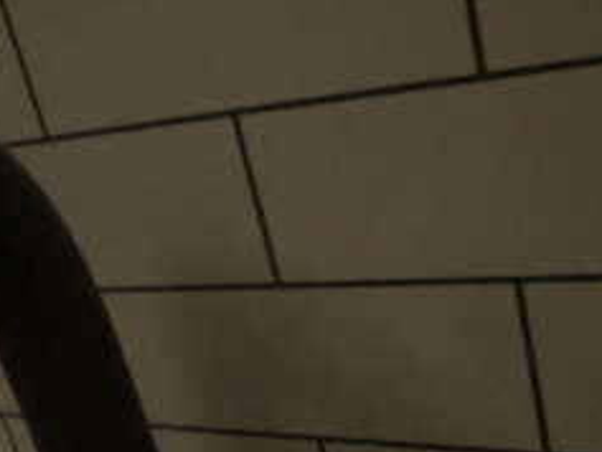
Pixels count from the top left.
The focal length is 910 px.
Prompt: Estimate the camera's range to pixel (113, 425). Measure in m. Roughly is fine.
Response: That's 0.18 metres.

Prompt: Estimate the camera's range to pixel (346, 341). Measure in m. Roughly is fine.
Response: That's 0.19 metres.

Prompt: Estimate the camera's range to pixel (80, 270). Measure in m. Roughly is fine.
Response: That's 0.17 metres.

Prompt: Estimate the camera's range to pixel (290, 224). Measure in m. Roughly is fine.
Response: That's 0.18 metres.

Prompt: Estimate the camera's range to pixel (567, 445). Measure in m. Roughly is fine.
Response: That's 0.17 metres.

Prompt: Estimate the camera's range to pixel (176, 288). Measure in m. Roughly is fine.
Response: That's 0.20 metres.

